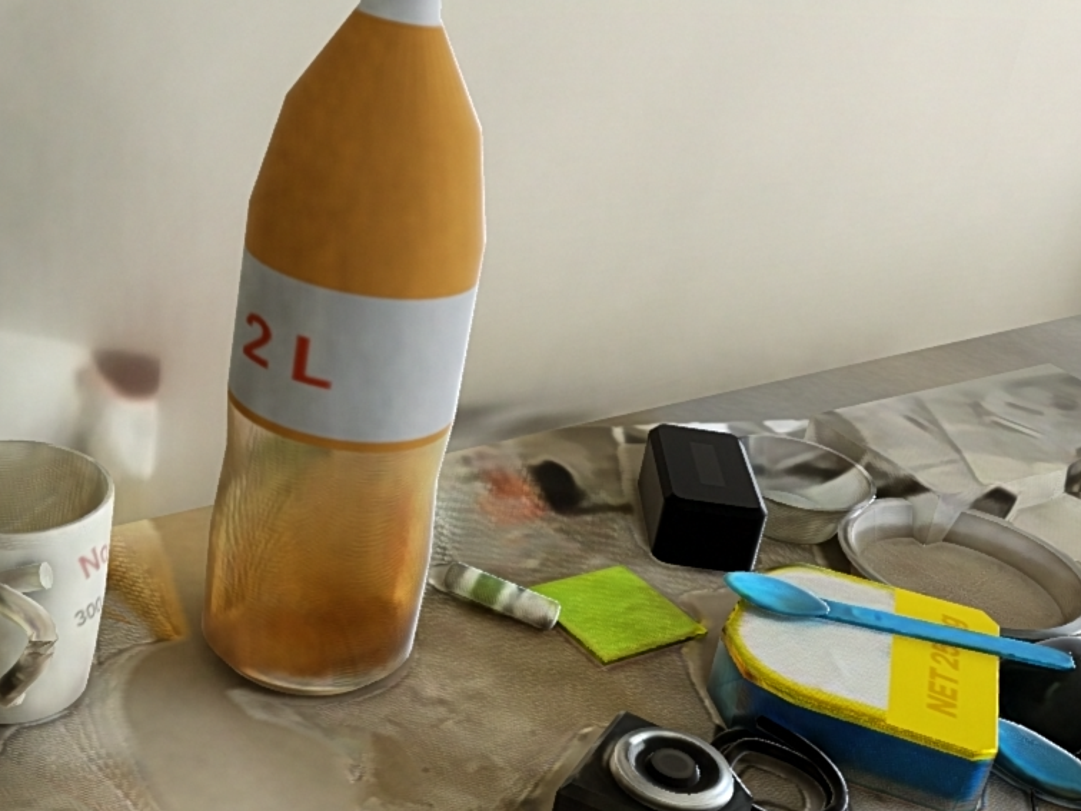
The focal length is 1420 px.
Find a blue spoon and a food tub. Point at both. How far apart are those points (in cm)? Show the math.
Blue spoon: pixel (792, 605), depth ≈ 74.1 cm
Food tub: pixel (888, 681), depth ≈ 70.5 cm
Difference across the image ≈ 5.4 cm
Depth difference = 74.1 − 70.5 = 3.6 cm
Total distance = √(difference across the image² + depth difference²) = √(5.4² + 3.6²) = 6.5 cm
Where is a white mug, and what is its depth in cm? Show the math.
Location: (23, 562)
Edge pixels: (8, 440), (8, 723)
Apparent size = 723 − 440 = 283 px
Actual size ≈ 12.3 cm
Depth = focal length × actual size ÷ apparent size = 1420 × 12.3 ÷ 283 = 61.7 cm
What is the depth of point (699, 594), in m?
0.828
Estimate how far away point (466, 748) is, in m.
0.661
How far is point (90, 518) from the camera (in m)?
0.587
